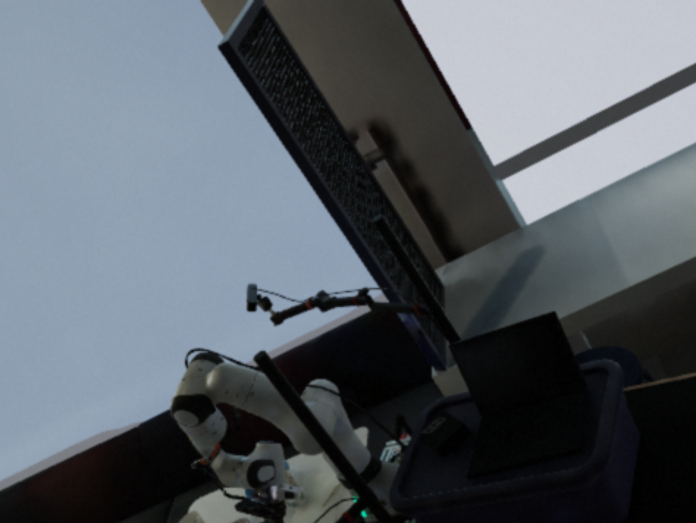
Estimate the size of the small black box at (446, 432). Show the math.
Actual size ≈ 10.2 cm
Edge pixels: (431, 448), (459, 420)
Apparent size = sqrt((459 - 431)^2 + (448 - 420)^2) = 40 px
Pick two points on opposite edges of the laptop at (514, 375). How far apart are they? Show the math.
Actual size ≈ 34.8 cm
Edge pixels: (503, 327), (535, 463)
Apparent size = sqrt((535 - 503)^2 + (463 - 327)^2) = 140 px
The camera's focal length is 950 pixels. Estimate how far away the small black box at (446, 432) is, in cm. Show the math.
Distance from the camera = focal length * actual size / apparent size = 950 * 10.2 / 40 = 242.2 cm
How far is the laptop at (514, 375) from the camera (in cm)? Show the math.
Distance from the camera = focal length * actual size / apparent size = 950 * 34.8 / 140 = 236.1 cm
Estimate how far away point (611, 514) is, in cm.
220.6
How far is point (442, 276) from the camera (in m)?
3.740
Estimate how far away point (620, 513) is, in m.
2.215
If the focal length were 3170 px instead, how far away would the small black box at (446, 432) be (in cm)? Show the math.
Distance from the camera = focal length * actual size / apparent size = 3170 * 10.2 / 40 = 808.3 cm
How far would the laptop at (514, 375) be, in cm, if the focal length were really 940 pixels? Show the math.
Distance from the camera = focal length * actual size / apparent size = 940 * 34.8 / 140 = 233.7 cm
